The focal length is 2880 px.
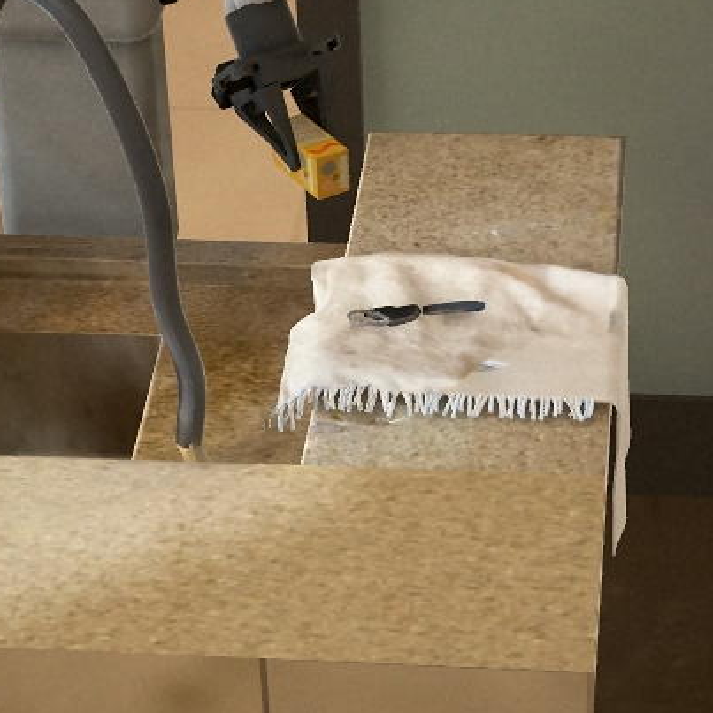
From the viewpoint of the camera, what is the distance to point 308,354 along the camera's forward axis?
230.8 cm

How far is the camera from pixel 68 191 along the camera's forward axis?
9.437ft

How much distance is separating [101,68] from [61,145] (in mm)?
737

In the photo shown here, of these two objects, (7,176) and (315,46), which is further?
(7,176)

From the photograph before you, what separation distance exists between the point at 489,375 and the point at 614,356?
104mm

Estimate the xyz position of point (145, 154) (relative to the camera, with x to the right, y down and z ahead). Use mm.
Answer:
(-156, -150, 2141)

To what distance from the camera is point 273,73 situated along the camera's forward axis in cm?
245.5

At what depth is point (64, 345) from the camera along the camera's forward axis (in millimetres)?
2630

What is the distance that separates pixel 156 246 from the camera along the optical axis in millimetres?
2177

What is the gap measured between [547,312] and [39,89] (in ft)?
2.297

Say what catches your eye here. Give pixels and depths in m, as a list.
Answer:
- white towel (522, 319): 2.340 m
- small yellow box (329, 163): 2.457 m
- dark grey tap (84, 34): 2.115 m

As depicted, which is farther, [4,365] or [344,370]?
[4,365]

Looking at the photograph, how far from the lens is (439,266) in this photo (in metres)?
2.386

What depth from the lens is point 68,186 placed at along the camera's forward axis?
2873 millimetres

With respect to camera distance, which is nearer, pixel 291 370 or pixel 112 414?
pixel 291 370

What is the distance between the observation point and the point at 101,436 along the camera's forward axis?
268.2 cm

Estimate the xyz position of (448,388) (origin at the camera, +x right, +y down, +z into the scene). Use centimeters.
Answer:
(7.2, 2.5, 225.8)

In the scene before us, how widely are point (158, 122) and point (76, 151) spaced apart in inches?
3.38
